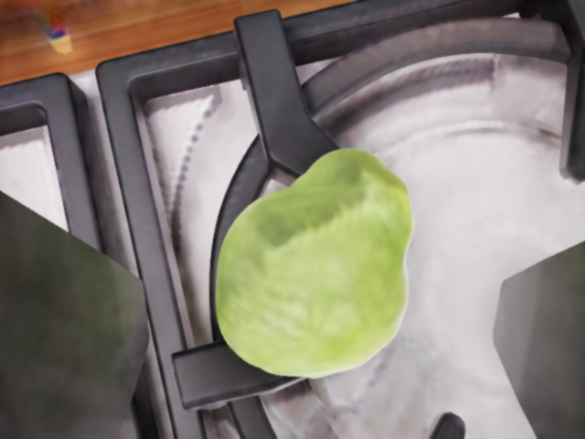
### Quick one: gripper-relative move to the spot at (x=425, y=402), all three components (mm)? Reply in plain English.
The TCP reaches the spot at (x=425, y=402) after a tool-frame translation of 21 mm to the right, 29 mm down and 10 mm forward.

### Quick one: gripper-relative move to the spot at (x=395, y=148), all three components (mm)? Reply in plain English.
The TCP reaches the spot at (x=395, y=148) after a tool-frame translation of 17 mm to the right, 9 mm up and 46 mm forward.

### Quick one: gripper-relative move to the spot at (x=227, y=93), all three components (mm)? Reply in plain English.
The TCP reaches the spot at (x=227, y=93) after a tool-frame translation of 19 mm to the left, 18 mm up and 57 mm forward.

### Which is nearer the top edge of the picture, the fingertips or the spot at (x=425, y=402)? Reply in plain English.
The fingertips are nearer the top of the picture than the spot at (x=425, y=402).

